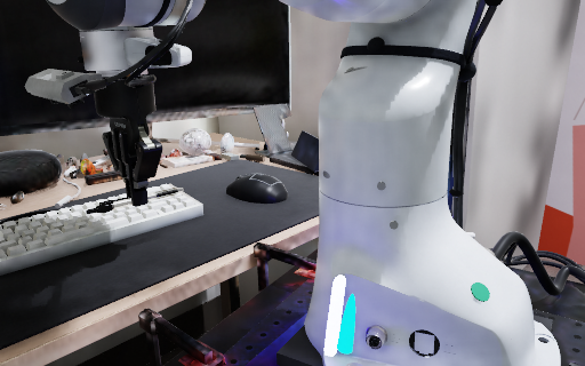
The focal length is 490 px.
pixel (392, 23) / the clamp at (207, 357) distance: 13.3 inches
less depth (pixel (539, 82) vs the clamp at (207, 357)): The clamp at (207, 357)
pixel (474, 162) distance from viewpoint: 63.1 inches
